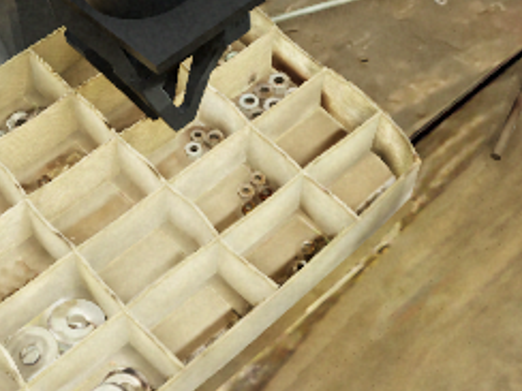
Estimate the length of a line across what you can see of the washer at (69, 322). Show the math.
Physical size ≈ 2.8 cm
Edge pixels: (53, 335), (94, 303)
Apparent size = √((94 − 53)² + (335 − 303)²) = 52 px
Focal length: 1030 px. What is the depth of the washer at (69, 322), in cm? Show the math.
Depth = focal length × physical size ÷ apparent size = 1030 × 2.8 ÷ 52 = 55.5 cm
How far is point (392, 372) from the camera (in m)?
0.549
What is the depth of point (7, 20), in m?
1.301
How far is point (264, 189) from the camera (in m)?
0.606
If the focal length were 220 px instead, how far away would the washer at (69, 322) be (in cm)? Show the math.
Depth = focal length × physical size ÷ apparent size = 220 × 2.8 ÷ 52 = 11.8 cm
